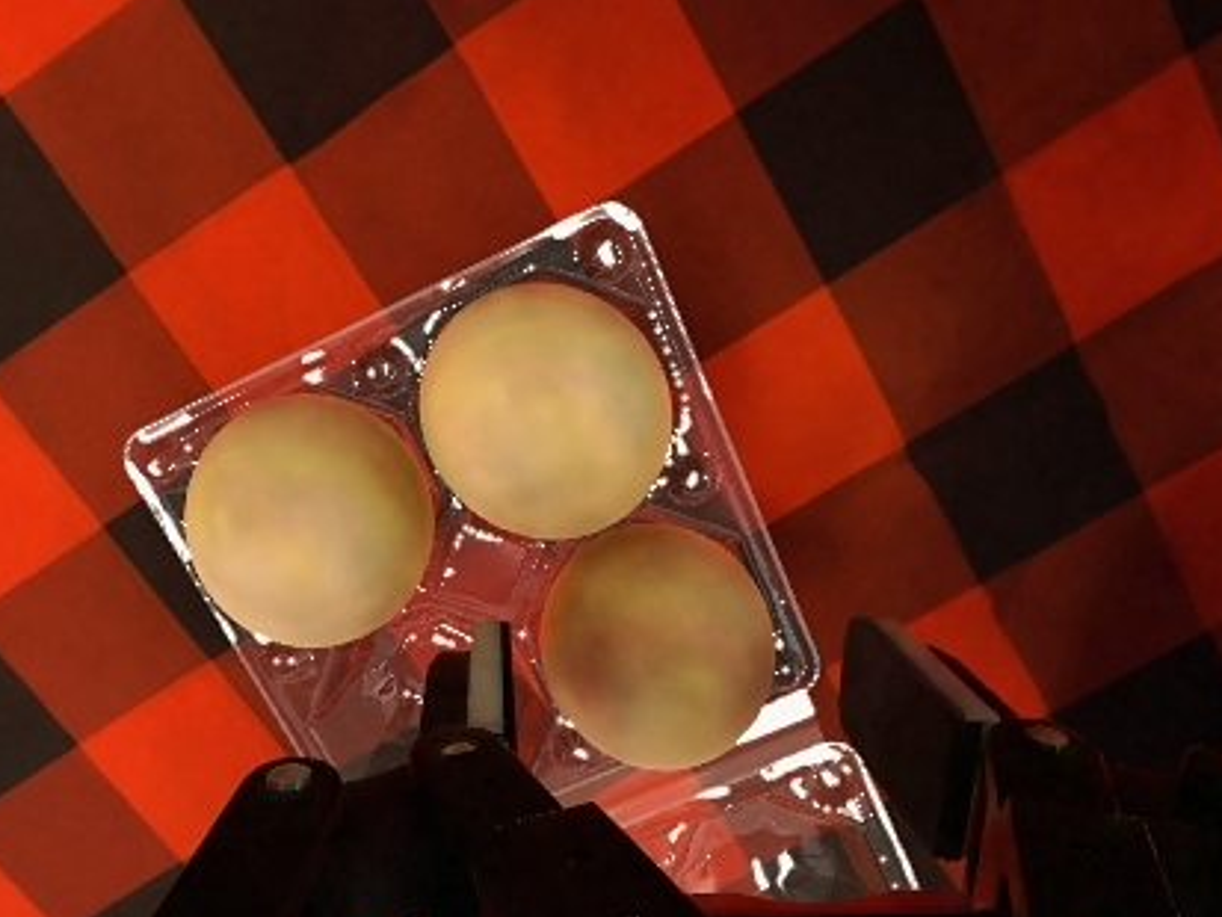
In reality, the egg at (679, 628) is 4.2 centimetres wide.
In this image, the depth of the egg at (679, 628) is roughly 15.9 centimetres.
